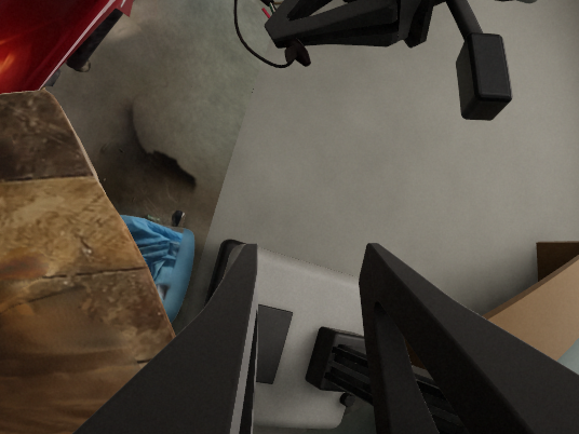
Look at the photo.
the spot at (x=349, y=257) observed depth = 129.5 centimetres
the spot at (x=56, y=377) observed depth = 13.4 centimetres
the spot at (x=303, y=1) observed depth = 21.6 centimetres
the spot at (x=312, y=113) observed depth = 125.8 centimetres
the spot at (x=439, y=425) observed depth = 58.8 centimetres
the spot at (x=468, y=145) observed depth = 164.5 centimetres
